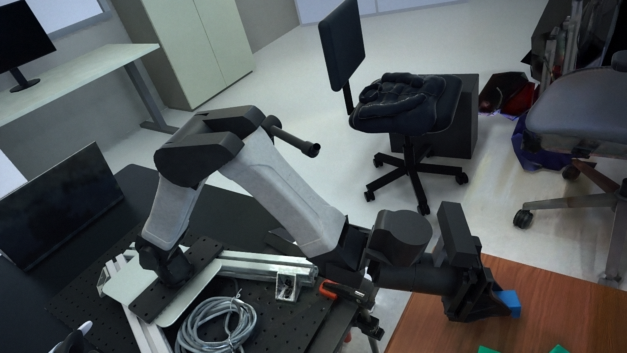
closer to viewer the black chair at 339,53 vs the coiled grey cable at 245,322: The coiled grey cable
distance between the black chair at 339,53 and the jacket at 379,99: 11 in
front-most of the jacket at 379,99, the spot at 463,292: The spot at 463,292
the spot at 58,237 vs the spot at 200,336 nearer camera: The spot at 200,336
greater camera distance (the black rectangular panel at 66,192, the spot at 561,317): The black rectangular panel at 66,192
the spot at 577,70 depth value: 57 in
